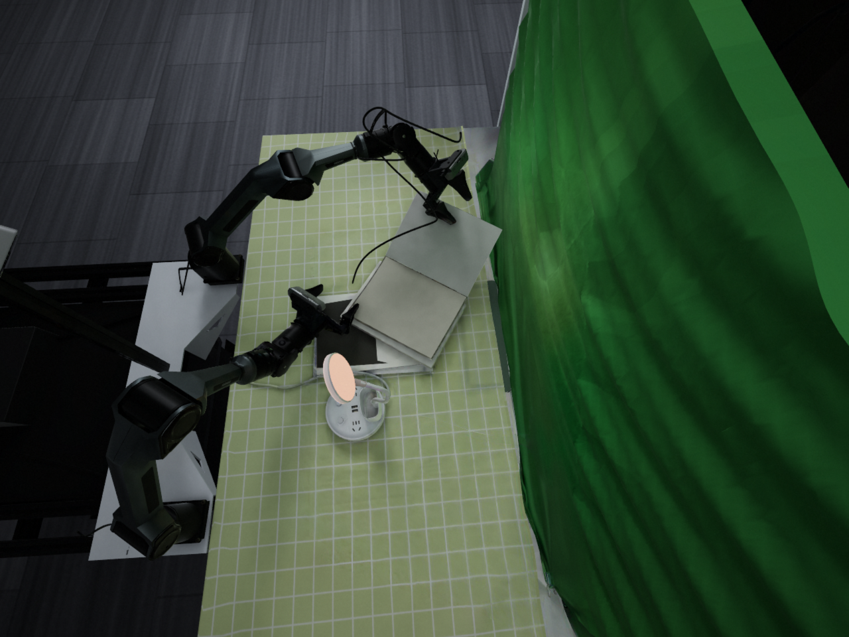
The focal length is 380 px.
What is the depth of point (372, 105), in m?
2.29
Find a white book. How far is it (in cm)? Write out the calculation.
Location: (413, 304)
Edge pixels: (388, 338), (461, 210)
Apparent size = √((461 − 388)² + (338 − 210)²) = 147 px
Real size ≈ 36.5 cm
Depth = focal length × real size / apparent size = 380 × 36.5 / 147 = 94.4 cm
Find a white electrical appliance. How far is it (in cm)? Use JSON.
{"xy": [365, 409], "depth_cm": 86.9}
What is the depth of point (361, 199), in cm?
112.1
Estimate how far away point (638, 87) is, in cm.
38.3
